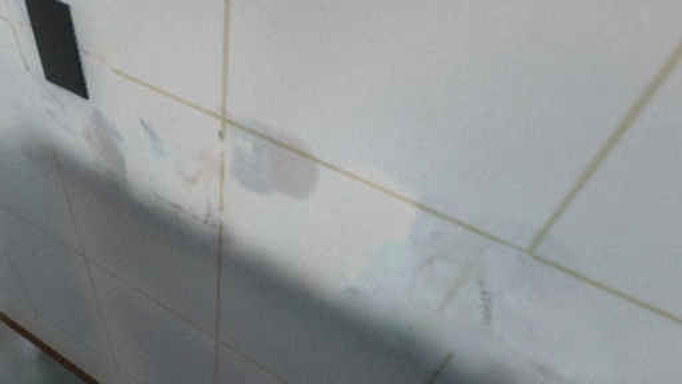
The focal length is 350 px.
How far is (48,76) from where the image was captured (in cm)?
49.5

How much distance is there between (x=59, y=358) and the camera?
119.3cm

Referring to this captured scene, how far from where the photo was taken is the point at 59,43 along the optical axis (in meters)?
0.453

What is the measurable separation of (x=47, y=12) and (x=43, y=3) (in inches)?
0.41

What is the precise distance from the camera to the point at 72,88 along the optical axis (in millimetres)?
486

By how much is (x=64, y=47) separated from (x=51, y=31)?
24mm

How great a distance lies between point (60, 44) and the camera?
453mm

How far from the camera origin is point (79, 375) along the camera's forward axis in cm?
116.5

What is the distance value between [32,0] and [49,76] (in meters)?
0.099

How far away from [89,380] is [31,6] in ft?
3.958

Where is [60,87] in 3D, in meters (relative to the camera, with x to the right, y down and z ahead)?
(-0.400, -0.149, 0.497)

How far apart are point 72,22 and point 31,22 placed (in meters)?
0.082

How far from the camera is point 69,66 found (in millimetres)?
465

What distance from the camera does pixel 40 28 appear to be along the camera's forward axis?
17.91 inches

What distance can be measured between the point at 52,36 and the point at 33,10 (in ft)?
0.116

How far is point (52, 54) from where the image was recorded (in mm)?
469

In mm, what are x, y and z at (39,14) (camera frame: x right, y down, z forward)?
(-384, -226, 443)

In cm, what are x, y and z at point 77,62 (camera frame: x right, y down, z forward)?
(-34.4, -17.0, 45.5)
